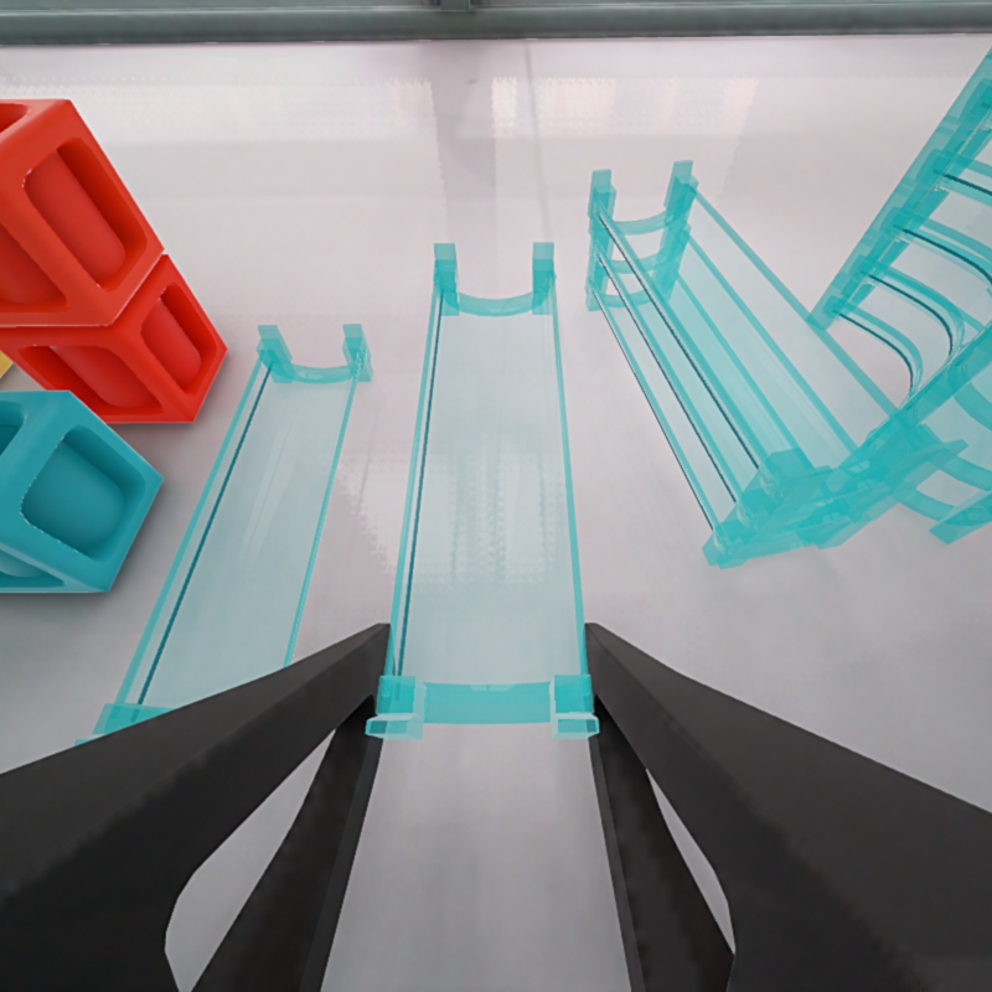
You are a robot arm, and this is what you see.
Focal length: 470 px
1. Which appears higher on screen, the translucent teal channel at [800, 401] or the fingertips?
the translucent teal channel at [800, 401]
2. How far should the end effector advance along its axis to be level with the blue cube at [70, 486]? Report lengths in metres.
0.045 m
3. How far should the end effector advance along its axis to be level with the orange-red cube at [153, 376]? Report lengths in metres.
0.084 m
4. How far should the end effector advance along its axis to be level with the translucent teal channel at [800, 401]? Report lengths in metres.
0.054 m
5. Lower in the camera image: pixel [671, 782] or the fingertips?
pixel [671, 782]
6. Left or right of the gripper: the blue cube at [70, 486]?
left
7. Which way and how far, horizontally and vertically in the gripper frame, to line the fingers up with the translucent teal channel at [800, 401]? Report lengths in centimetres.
8.9 cm right, 4.6 cm up
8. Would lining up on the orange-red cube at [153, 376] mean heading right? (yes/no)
no
